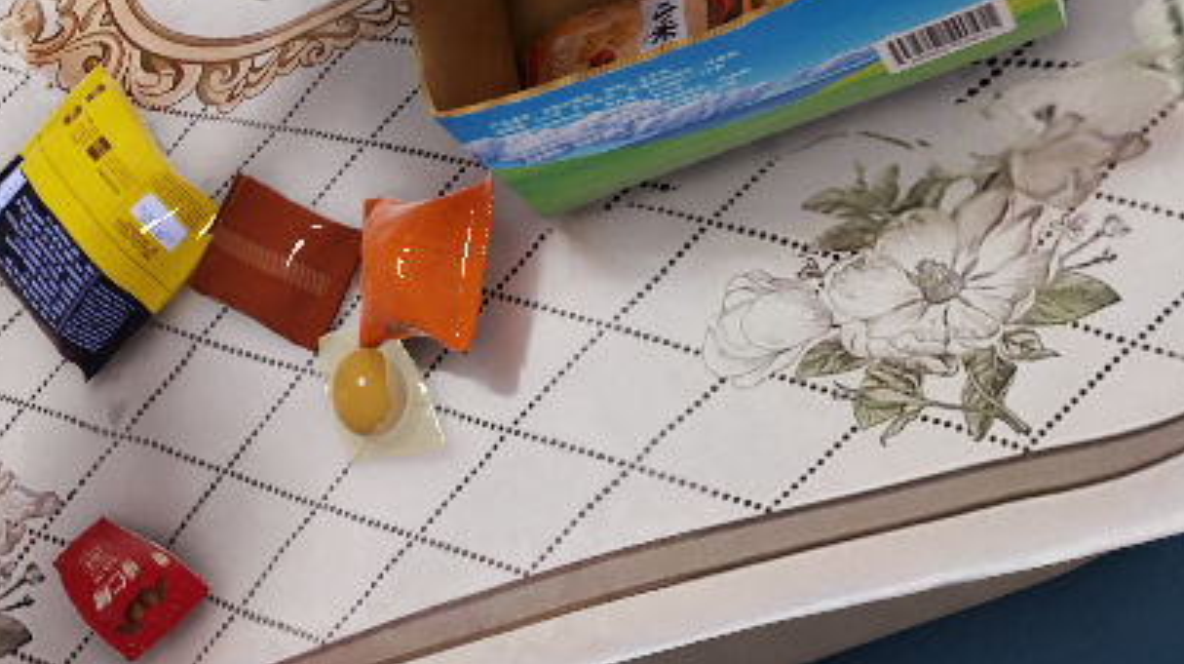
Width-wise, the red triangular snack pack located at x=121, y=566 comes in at 0.061 metres.
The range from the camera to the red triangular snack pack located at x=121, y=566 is 0.928 metres.
